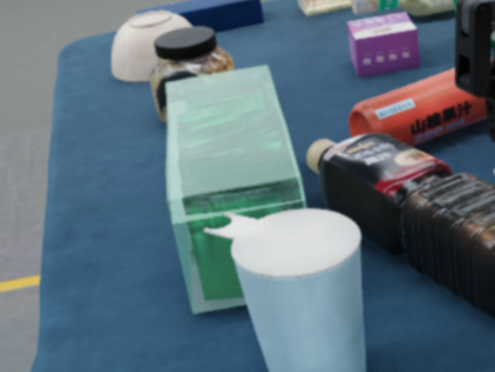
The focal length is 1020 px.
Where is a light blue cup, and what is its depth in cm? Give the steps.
Location: (296, 329)
Opposite edges: (257, 336), (362, 321)
Size in pixels = √((362 − 257)² + (336 − 321)²) = 106 px
True size ≈ 6.6 cm
Distance from the camera = focal length × true size / size in pixels = 1020 × 6.6 / 106 = 63.5 cm
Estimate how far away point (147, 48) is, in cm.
120.8
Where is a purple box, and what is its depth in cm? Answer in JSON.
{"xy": [367, 55], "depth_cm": 110.9}
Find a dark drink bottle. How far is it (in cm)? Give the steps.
Location: (384, 199)
Opposite edges: (414, 268), (471, 175)
Size in pixels = √((471 − 414)² + (268 − 175)²) = 109 px
True size ≈ 7.9 cm
Distance from the camera = focal length × true size / size in pixels = 1020 × 7.9 / 109 = 73.9 cm
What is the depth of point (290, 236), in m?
0.626
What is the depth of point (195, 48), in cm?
104.7
